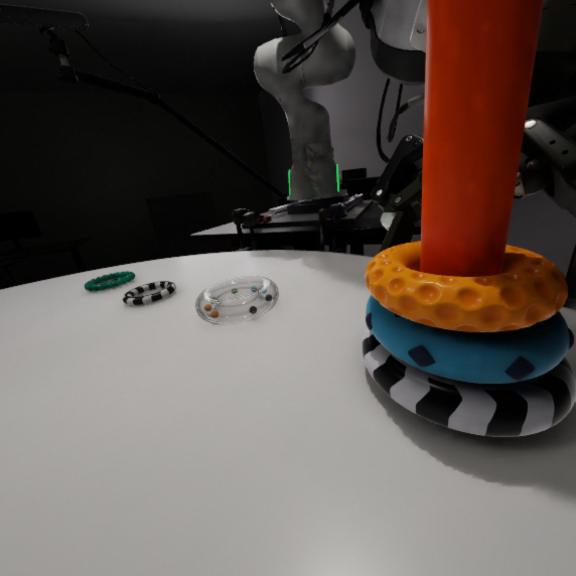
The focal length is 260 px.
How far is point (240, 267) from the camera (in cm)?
41.8
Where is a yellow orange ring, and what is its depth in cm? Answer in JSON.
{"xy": [405, 291], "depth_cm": 11.3}
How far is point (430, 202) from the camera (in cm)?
12.6
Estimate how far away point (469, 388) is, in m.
0.12
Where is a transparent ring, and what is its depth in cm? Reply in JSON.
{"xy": [221, 293], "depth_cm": 27.9}
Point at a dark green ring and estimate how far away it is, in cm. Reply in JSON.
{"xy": [129, 278], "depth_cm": 39.8}
